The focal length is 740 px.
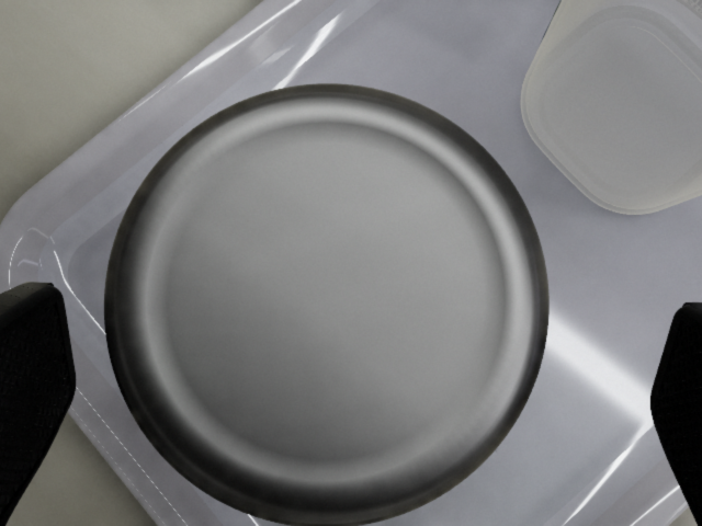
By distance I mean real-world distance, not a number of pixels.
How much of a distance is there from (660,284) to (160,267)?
0.563 feet

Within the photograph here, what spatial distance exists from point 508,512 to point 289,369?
5.58 inches

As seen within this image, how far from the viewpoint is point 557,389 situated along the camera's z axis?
0.723 feet

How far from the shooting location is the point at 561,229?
0.741 ft

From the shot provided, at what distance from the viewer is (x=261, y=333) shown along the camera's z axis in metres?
0.100

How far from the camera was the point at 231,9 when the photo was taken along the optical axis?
238 mm

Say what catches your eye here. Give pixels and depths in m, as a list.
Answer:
- metal cup [411, 298]: 0.100 m

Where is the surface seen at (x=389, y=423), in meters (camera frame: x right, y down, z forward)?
(0.005, 0.021, 0.098)

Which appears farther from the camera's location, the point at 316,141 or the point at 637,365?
the point at 637,365

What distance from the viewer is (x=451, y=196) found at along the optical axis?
0.333 feet

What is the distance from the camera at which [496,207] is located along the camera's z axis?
10.0 cm

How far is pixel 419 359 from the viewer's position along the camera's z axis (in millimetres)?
99

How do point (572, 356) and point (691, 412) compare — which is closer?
point (691, 412)

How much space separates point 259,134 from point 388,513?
0.176ft

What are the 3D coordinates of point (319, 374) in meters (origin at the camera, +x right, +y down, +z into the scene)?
(-0.004, 0.015, 0.099)

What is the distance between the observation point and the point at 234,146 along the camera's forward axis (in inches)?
4.01
